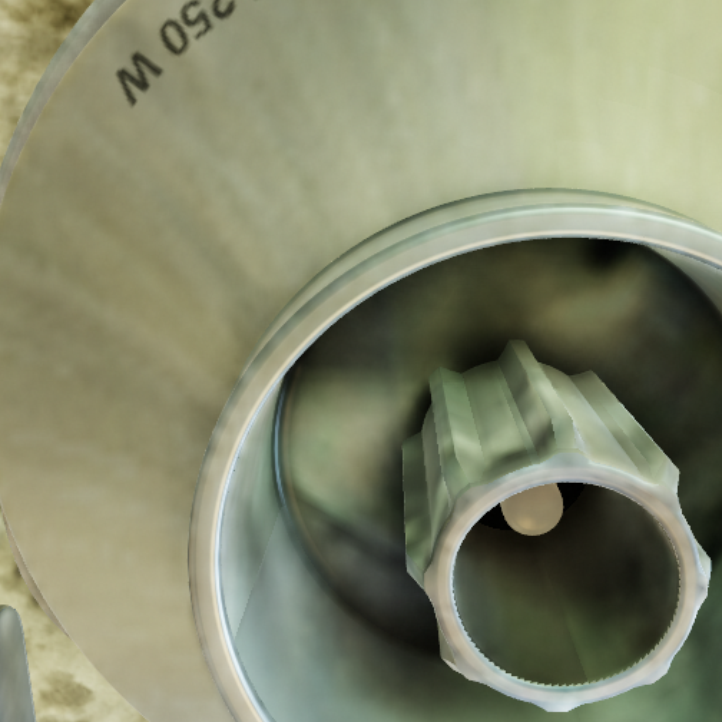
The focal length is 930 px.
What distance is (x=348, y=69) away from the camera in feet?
0.278

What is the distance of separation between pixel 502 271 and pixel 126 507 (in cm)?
4.4

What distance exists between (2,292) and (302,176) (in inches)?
1.80

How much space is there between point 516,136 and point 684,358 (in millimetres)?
32

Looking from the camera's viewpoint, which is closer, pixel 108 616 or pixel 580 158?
pixel 580 158

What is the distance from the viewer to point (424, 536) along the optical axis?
0.072 metres

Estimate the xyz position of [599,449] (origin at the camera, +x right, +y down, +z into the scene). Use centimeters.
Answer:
(1.8, 0.7, 6.9)

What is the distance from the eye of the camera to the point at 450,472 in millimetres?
69

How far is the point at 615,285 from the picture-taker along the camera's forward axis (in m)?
0.092

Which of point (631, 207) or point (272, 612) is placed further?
point (272, 612)

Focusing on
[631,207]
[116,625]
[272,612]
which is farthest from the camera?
[116,625]

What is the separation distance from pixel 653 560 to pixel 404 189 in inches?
1.41

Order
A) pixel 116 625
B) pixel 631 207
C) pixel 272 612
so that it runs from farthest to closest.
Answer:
pixel 116 625
pixel 272 612
pixel 631 207

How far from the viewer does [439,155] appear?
76 millimetres

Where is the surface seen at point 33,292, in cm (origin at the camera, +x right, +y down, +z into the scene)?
(-3.6, -0.7, 10.3)

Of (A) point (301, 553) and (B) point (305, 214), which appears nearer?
(B) point (305, 214)

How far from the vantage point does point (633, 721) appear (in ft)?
0.294

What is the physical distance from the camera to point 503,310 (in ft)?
0.304

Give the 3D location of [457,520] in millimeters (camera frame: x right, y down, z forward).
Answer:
(7, 11, 67)

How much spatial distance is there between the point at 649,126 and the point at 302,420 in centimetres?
4.4

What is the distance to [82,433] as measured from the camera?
0.322 feet

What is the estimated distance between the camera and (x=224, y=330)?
80 mm
